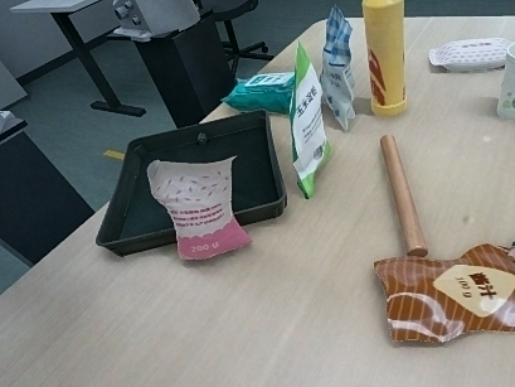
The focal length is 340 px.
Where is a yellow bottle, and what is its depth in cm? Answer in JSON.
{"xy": [390, 10], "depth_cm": 50.1}
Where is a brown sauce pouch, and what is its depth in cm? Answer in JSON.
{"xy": [498, 300], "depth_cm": 35.7}
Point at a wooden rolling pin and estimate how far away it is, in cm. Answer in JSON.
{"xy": [413, 241], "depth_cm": 40.6}
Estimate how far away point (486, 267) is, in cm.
37.9
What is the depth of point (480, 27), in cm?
82.7
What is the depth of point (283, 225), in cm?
49.4
